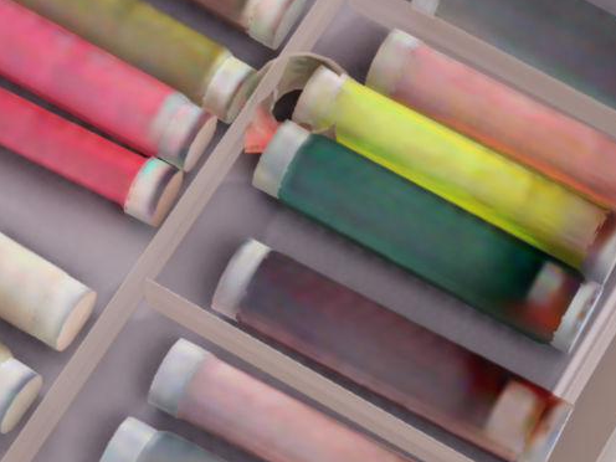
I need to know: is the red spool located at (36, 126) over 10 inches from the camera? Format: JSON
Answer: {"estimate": true}
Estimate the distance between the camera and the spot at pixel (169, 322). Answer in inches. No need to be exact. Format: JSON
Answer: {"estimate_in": 16}
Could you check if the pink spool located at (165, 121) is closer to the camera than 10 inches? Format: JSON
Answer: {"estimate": false}
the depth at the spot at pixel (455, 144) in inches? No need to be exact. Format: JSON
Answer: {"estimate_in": 16}
